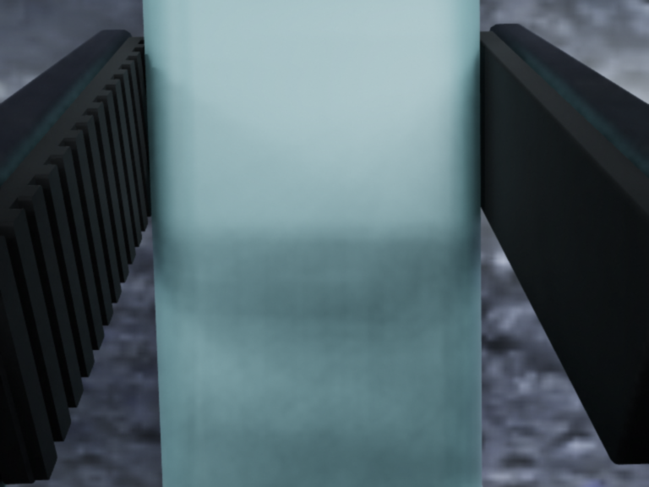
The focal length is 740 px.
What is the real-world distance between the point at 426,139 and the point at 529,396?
0.066m

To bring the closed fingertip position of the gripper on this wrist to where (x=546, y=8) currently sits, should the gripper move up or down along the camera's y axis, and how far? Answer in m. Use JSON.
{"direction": "up", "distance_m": 0.022}

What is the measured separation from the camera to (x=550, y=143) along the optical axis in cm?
7.1

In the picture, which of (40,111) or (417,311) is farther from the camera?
(417,311)

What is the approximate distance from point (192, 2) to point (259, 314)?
0.039 m

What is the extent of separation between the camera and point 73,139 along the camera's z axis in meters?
0.066

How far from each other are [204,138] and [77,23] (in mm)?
57

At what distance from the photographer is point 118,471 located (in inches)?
5.34

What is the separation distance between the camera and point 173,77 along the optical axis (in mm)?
91

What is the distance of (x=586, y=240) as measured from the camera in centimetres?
6.2

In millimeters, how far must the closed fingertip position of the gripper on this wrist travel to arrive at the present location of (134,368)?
61

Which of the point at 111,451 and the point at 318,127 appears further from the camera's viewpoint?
the point at 111,451

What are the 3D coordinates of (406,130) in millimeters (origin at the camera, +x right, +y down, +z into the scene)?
(10, -14, 92)

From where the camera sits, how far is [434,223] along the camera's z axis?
3.67 inches

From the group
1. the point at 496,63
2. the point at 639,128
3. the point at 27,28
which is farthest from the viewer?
the point at 27,28

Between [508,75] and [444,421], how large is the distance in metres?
0.044

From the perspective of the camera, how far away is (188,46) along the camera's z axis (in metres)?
0.091

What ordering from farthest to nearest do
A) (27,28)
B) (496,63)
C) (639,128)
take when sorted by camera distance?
1. (27,28)
2. (496,63)
3. (639,128)

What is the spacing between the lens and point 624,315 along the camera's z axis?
5.5cm

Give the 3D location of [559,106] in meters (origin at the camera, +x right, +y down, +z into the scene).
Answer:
(0.023, -0.014, 0.073)

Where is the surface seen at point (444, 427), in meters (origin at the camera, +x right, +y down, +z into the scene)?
(0.016, 0.024, 0.096)

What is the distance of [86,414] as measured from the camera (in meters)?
0.135

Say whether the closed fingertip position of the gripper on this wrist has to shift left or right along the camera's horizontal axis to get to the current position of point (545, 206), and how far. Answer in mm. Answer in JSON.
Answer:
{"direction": "right", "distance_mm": 23}

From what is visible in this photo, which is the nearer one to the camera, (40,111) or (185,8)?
(40,111)

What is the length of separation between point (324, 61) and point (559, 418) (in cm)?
8.4

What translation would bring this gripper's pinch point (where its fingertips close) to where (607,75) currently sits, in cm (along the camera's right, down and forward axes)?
(5.4, -1.0, 2.7)
